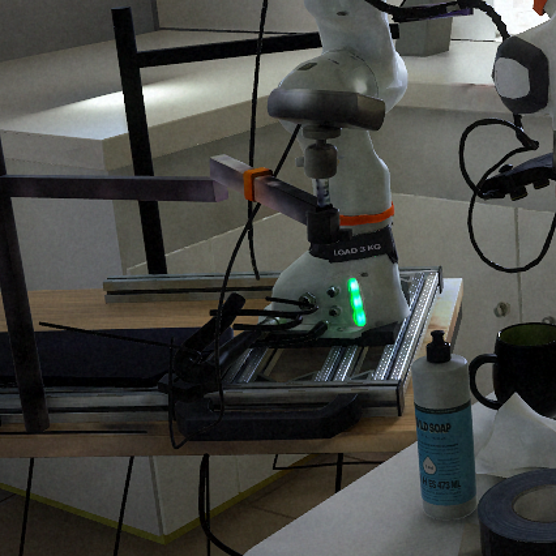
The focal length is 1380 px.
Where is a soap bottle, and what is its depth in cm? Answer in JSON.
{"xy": [443, 484], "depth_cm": 149.6}
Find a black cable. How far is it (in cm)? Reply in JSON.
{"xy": [281, 326], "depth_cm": 177.1}
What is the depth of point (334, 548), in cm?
146.8
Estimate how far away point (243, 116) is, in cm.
295.9
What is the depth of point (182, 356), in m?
1.813
